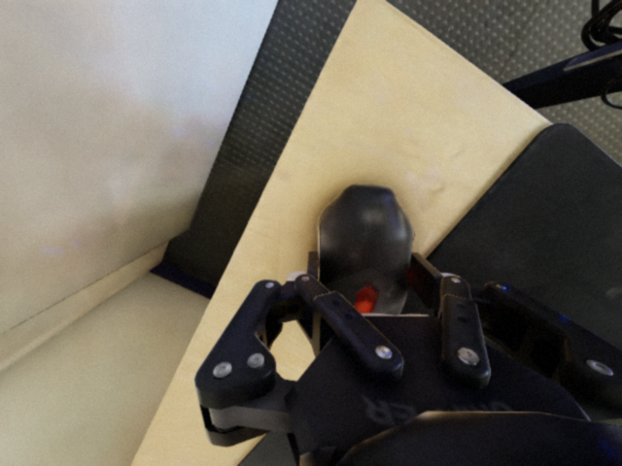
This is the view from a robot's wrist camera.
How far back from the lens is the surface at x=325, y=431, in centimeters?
5.4 cm
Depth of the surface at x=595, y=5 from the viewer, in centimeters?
29.0 cm
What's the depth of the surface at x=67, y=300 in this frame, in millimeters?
596 mm
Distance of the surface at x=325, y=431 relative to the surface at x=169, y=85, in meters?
0.637 m
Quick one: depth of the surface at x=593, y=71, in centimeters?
40.9 cm
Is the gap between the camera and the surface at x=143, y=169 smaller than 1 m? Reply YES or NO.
YES
